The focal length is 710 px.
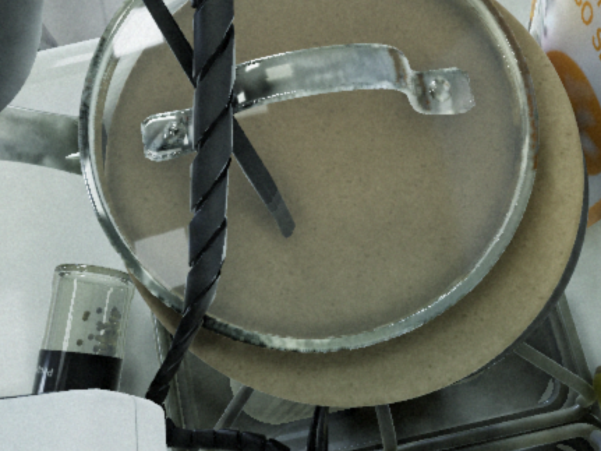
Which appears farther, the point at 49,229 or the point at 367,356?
the point at 49,229

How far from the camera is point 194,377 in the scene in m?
0.389

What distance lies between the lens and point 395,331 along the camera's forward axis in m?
0.243

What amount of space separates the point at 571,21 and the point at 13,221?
1.036 feet

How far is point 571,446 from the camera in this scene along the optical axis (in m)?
0.368

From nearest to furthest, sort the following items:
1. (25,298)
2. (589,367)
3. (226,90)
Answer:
(226,90)
(589,367)
(25,298)

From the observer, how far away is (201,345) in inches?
9.98

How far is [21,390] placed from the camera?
388 mm

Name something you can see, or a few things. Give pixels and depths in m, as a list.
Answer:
- grate [576,381]: 0.339 m

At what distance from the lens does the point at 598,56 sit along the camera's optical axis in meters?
0.290

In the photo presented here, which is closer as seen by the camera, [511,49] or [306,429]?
[511,49]

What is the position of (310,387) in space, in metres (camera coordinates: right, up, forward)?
(0.003, -0.057, 0.251)

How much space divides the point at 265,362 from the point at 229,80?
0.350 ft

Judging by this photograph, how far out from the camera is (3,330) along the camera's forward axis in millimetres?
397

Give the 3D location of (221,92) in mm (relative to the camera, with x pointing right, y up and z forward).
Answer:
(-22, 36, 193)

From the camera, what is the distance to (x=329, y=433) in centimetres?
38.2

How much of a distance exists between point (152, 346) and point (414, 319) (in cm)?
19.3

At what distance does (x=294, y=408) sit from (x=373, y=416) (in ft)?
0.141
